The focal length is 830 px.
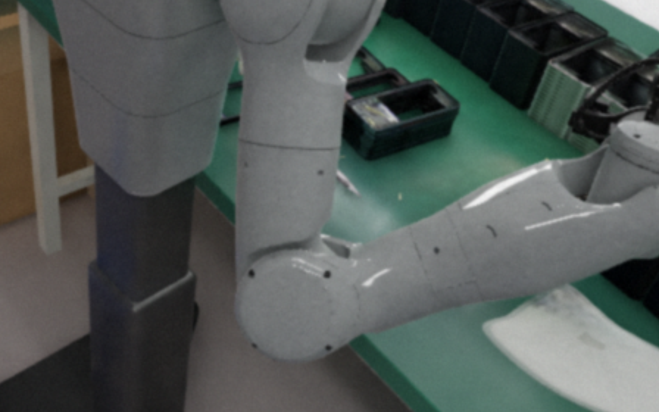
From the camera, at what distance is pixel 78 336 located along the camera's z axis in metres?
1.802

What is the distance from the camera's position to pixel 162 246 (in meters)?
1.077

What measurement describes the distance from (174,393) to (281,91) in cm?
77.8

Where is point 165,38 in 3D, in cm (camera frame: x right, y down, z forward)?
(-15.9, -16.1, 78.0)

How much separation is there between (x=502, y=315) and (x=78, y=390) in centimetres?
96.7

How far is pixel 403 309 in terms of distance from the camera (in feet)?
2.400

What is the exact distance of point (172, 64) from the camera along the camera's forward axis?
2.669ft

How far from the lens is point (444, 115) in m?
1.255

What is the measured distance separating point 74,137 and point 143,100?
1218 mm

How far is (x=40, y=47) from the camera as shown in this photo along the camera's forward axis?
1574 millimetres

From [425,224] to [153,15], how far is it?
31.7 centimetres

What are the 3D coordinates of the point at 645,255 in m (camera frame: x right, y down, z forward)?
(0.261, 0.041, 0.726)

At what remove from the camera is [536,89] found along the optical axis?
4.479 ft

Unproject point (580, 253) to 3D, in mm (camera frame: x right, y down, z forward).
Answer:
(201, 38, 700)

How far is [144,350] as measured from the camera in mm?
1181

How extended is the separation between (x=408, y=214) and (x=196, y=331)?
87.2 centimetres

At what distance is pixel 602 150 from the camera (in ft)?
2.528
